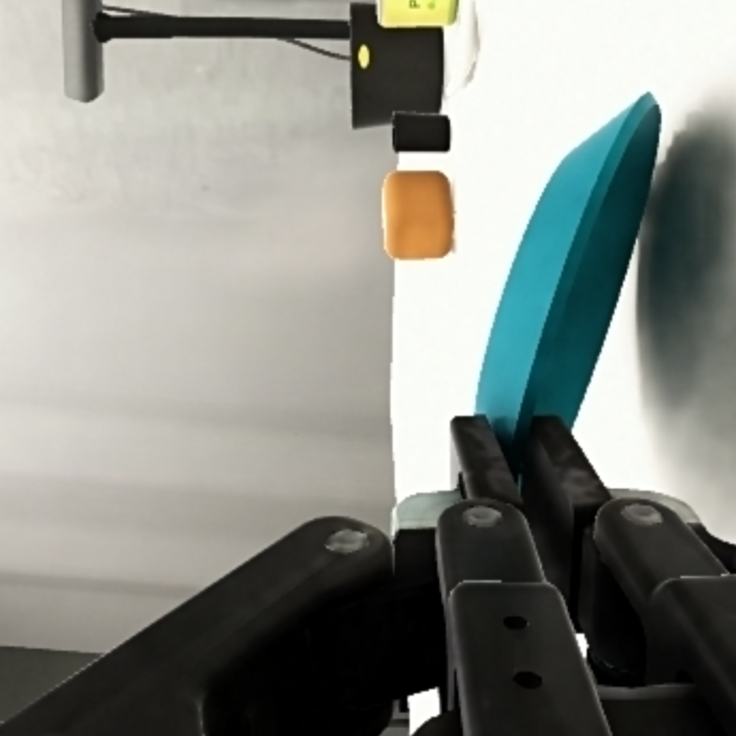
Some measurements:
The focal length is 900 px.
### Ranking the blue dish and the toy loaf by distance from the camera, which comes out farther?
toy loaf

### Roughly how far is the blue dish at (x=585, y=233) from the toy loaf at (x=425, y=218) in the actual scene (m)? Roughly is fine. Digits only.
0.46

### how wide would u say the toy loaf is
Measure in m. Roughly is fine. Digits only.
0.05

